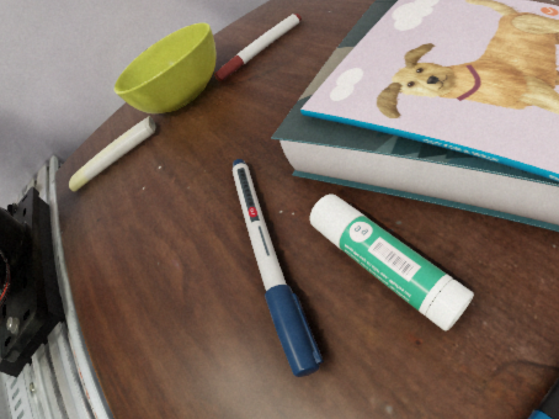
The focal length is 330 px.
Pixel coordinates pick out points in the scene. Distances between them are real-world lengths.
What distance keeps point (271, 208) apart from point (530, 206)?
0.137 m

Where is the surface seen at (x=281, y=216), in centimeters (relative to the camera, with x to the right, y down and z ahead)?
(0.1, 0.4, 18.8)

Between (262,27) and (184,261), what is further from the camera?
(262,27)

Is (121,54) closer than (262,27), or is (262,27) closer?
(262,27)

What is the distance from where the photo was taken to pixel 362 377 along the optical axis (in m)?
0.123

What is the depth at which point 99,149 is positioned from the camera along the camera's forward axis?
13.67 inches

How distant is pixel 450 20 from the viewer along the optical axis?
0.164m

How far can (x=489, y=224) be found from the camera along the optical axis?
0.442 feet

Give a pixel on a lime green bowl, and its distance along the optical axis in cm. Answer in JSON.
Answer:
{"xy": [166, 77], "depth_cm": 25.9}

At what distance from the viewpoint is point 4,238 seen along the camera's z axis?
0.724 feet

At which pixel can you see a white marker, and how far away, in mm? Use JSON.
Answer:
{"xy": [244, 190], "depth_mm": 195}

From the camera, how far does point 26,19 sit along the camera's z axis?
0.992ft

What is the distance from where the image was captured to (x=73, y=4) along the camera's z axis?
0.333 metres

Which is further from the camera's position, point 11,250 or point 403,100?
point 11,250

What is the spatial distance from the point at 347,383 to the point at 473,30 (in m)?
0.202

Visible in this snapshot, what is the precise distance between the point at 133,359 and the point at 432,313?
16.7cm

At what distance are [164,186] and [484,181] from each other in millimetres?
219

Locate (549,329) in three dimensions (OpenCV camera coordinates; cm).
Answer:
(10.9, 5.3, 9.8)

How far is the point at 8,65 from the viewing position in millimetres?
318
